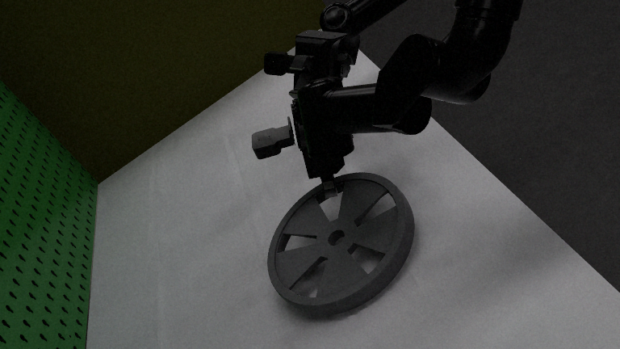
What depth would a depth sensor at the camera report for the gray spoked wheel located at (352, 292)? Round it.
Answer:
1.2 metres
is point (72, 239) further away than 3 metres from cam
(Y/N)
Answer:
N
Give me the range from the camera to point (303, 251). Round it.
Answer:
1.3 metres
